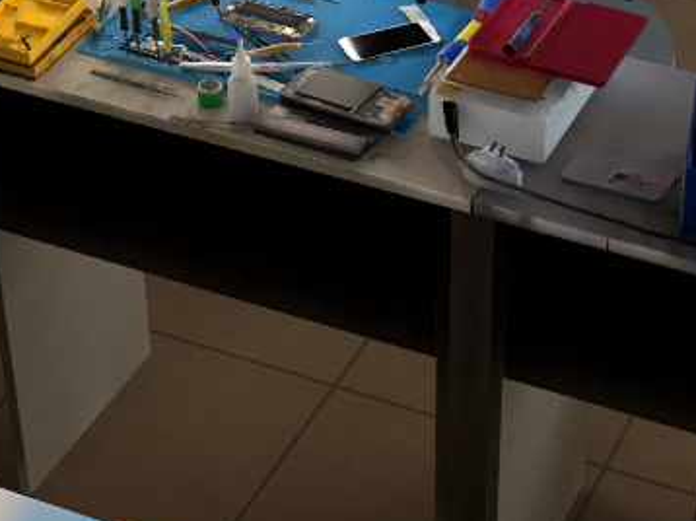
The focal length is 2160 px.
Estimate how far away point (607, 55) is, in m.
2.60
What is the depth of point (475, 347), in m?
2.77
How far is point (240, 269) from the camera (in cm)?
273.6
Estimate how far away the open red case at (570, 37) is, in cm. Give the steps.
Real span ≈ 20.3 cm
Endpoints: (474, 13), (627, 52)
Span in pixels = √((627 − 474)² + (52 − 13)²) = 158 px
Depth = focal length × real span / span in pixels = 2160 × 20.3 / 158 = 277.5 cm
